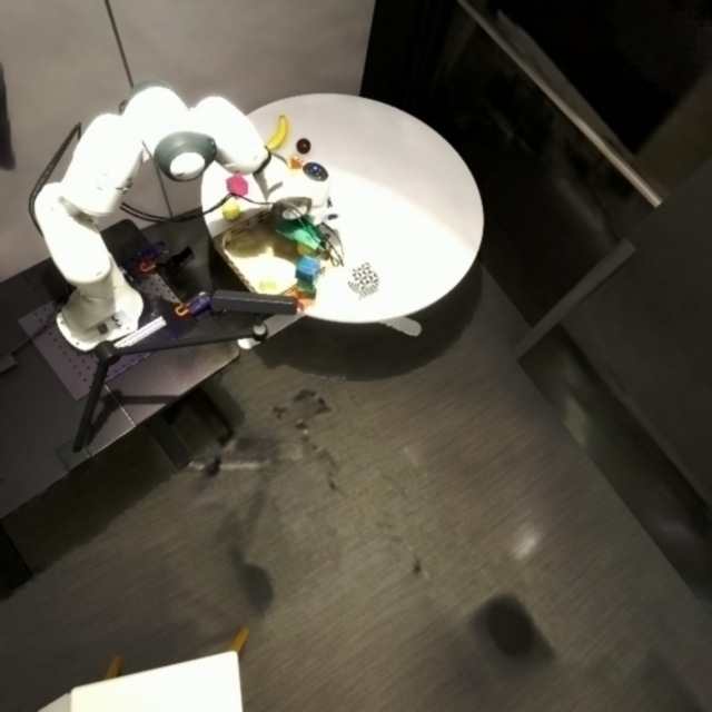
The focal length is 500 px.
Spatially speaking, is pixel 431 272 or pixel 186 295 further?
pixel 431 272

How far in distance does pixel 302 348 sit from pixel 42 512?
1182 mm

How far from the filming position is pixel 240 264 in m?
1.594

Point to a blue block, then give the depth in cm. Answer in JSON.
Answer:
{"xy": [306, 272], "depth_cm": 137.6}

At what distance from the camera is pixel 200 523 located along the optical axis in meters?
1.939

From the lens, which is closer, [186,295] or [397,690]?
[186,295]

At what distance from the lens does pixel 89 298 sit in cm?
126.3

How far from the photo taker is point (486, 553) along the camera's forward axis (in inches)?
81.16

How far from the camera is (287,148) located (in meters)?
1.809

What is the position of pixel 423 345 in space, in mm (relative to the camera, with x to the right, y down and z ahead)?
(320, -50, 2387)

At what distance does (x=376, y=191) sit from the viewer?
1.795 m

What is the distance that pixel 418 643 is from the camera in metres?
1.895

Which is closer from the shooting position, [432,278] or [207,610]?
[432,278]

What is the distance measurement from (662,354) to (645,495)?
72.3 centimetres

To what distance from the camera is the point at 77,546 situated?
184.5 centimetres

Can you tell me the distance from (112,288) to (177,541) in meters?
1.086

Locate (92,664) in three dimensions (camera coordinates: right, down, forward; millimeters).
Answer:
(-899, 1055, 1717)

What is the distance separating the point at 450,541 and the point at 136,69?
211.9 cm
